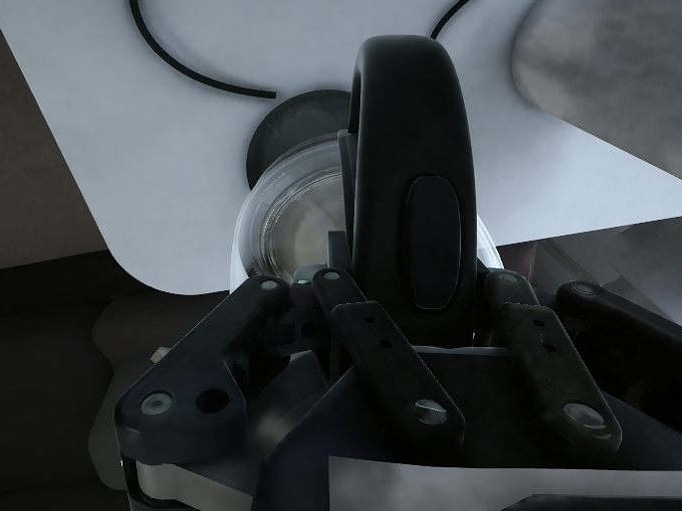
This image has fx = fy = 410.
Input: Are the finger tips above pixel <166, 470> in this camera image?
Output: yes
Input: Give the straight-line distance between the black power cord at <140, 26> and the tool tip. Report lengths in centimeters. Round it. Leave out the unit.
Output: 27
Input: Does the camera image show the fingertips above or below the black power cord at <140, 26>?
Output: below
